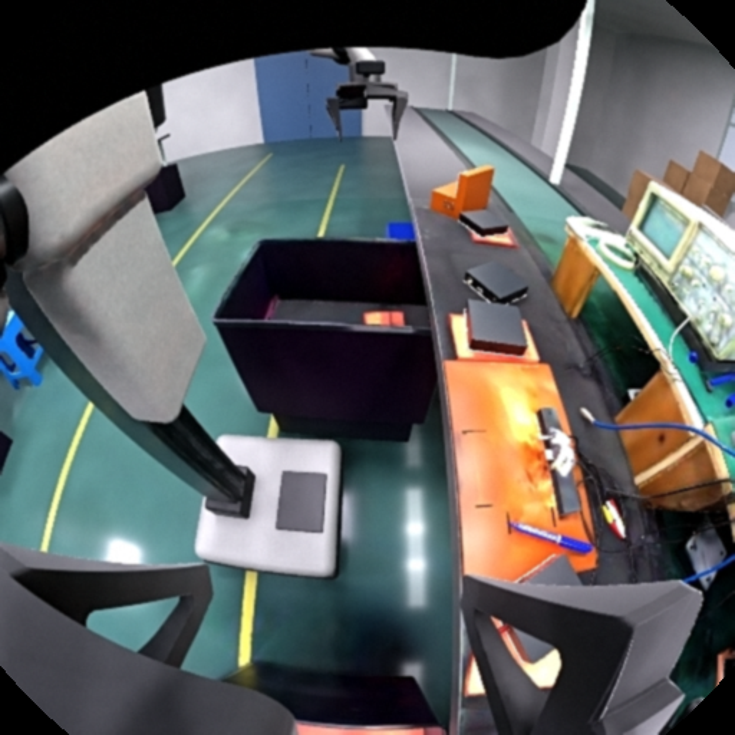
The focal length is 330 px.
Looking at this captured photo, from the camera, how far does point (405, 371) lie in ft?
2.854

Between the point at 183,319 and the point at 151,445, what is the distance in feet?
1.058

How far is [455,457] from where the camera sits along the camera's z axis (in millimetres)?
432

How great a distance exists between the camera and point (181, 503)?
3.624ft

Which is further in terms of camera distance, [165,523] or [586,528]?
[165,523]

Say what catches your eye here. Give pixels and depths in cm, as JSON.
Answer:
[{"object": "bench oscilloscope", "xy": [658, 239], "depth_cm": 38.4}, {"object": "orange board", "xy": [539, 462], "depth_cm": 41.9}]

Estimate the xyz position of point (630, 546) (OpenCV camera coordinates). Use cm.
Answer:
(39.6, 26.8, 32.3)

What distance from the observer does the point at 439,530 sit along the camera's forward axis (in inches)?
42.18

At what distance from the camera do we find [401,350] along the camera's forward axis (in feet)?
2.650

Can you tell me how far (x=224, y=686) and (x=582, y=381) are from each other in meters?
0.645

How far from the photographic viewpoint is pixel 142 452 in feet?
4.035

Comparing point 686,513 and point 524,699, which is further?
point 686,513

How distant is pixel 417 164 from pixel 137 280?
4.410ft

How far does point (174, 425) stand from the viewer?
22.46 inches

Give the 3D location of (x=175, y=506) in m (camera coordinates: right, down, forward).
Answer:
(-0.786, 0.568, 1.094)

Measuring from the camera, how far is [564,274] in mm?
628

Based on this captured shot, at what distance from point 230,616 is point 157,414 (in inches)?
38.29

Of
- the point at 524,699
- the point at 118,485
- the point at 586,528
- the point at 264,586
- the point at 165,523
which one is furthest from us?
the point at 118,485
